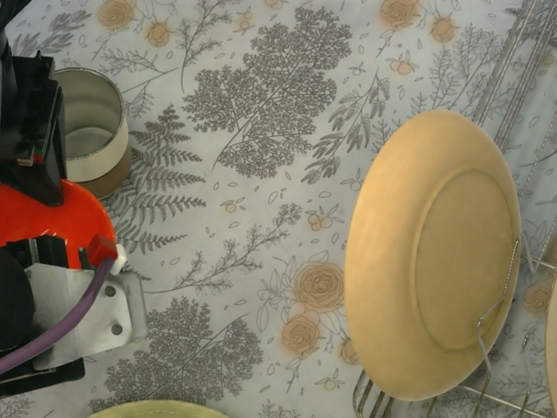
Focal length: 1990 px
Checking: how far is the point at 63,219 from my camera right now?
Answer:
roughly 134 cm
From where this photo was taken, how far away is the point at 394,306?
Answer:
roughly 128 cm
Determine the distance from the point at 394,306 to the yellow dish at 404,279.
Answer:
roughly 2 cm
How far back from the lens is the point at 262,56?
Answer:
roughly 154 cm
